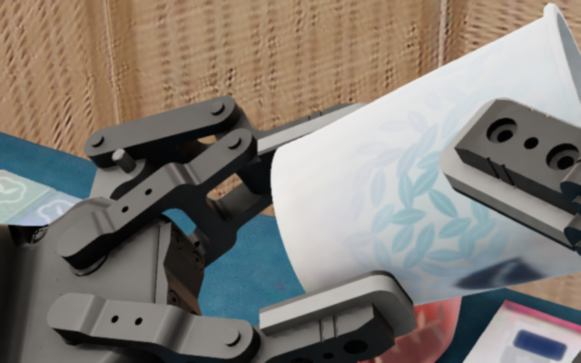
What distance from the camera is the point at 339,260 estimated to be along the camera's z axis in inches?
12.05

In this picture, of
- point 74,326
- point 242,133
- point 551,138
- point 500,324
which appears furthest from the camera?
point 500,324

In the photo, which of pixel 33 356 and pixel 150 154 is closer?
pixel 33 356

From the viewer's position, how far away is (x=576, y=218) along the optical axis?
0.697 ft

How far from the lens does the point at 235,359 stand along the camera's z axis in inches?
12.04

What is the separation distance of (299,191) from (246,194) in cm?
6.3

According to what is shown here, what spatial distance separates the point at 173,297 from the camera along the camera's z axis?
0.338 meters

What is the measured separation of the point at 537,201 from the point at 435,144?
2.69 inches

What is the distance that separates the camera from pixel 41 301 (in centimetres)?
35.7

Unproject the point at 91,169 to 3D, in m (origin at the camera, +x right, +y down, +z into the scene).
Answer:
(-0.159, -0.010, 0.927)

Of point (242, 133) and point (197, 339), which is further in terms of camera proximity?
point (242, 133)

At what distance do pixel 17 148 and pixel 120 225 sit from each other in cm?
63.1

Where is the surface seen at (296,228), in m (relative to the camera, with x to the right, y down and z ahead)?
(0.002, 0.012, 0.309)

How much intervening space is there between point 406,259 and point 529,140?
0.259ft

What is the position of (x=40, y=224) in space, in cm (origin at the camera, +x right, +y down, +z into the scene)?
(-17.0, 2.9, 78.8)

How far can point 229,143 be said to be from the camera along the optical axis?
0.357 meters

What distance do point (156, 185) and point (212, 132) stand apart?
2.9cm

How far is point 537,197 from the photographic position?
0.745ft

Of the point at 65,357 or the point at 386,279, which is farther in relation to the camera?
the point at 65,357

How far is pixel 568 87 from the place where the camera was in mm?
276

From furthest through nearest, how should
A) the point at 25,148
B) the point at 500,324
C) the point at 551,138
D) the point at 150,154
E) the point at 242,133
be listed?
the point at 25,148 > the point at 500,324 > the point at 150,154 > the point at 242,133 > the point at 551,138

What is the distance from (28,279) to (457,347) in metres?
0.428

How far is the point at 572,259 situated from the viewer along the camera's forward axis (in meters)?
0.294
